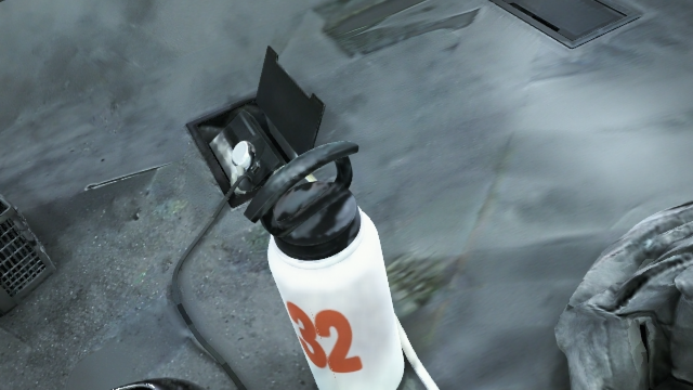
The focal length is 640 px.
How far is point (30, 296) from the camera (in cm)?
79.7
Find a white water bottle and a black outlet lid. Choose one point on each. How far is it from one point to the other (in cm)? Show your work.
White water bottle: pixel (338, 296), depth ≈ 48.4 cm
Black outlet lid: pixel (303, 114), depth ≈ 88.8 cm
Gap in the image plane ≈ 19.7 cm
Depth gap = 88.8 - 48.4 = 40.4 cm
Distance = √(gap in the image plane² + depth gap²) = √(19.7² + 40.4²) = 44.9 cm
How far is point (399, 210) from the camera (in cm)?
79.2
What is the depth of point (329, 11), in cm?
118.8
